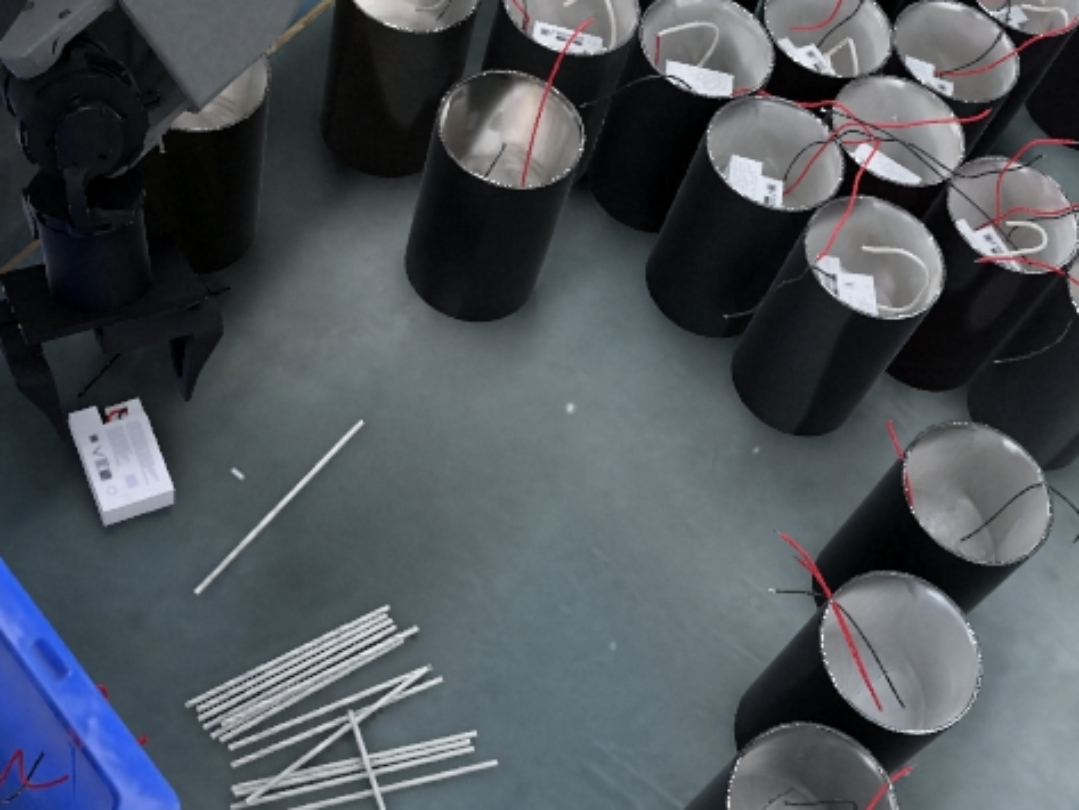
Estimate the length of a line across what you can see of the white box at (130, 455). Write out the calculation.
Real size ≈ 4.6 cm
Endpoints: (84, 471), (157, 446)
Size in the image = √((157 − 84)² + (471 − 446)²) = 77 px
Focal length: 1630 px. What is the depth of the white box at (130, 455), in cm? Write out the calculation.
Distance = focal length × real size ÷ size in the image = 1630 × 4.6 ÷ 77 = 97.4 cm
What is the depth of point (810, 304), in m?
1.030
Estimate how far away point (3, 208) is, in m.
1.106
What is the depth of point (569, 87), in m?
1.095
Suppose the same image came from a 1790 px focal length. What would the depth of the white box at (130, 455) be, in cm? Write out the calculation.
Distance = focal length × real size ÷ size in the image = 1790 × 4.6 ÷ 77 = 106.9 cm
